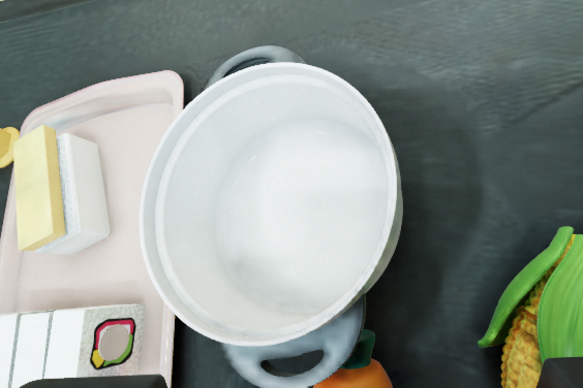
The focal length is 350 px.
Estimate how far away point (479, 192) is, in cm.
16.9
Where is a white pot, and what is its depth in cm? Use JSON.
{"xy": [320, 196], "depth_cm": 19.0}
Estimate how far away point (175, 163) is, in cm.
16.9
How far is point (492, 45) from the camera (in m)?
0.183
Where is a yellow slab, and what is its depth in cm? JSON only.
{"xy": [40, 223], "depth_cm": 20.5}
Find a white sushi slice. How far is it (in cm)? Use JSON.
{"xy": [37, 333], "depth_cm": 18.1}
